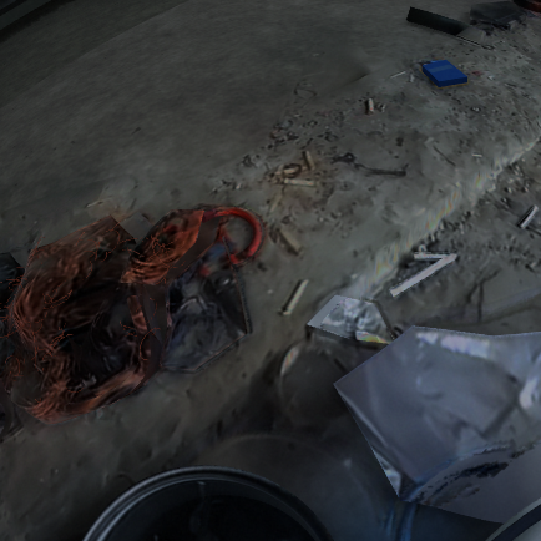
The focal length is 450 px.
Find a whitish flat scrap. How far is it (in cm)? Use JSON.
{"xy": [339, 313], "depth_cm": 39.5}
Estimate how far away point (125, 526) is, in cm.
28.0
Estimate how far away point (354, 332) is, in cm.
38.3
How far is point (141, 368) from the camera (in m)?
0.395
